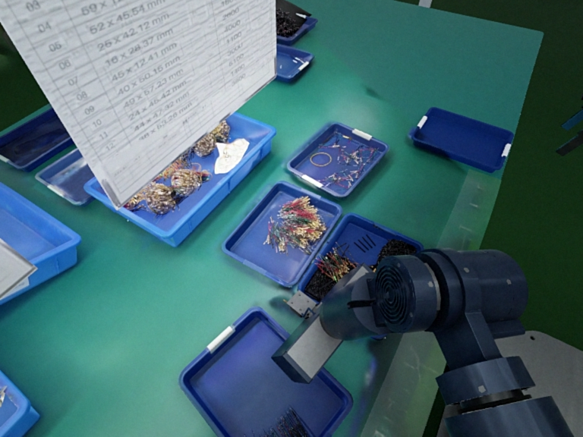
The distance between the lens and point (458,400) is 0.230 meters.
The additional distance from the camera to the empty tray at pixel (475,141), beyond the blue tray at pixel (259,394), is 0.357 meters.
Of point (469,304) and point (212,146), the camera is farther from point (212,146).
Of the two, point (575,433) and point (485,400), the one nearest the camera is point (485,400).
